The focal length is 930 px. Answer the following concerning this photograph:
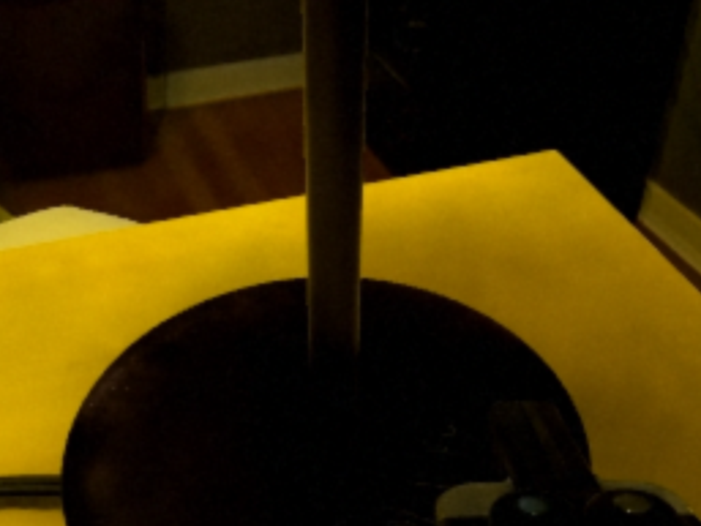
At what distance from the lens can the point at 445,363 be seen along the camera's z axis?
227 millimetres

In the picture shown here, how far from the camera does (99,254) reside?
31.5 centimetres

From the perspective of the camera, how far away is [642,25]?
1900 millimetres

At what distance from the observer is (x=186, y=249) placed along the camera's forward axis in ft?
1.041

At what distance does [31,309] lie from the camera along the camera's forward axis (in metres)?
0.292

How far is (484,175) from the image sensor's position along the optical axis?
35.5cm

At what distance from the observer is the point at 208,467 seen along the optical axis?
0.201 m

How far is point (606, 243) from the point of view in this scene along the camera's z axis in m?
0.320
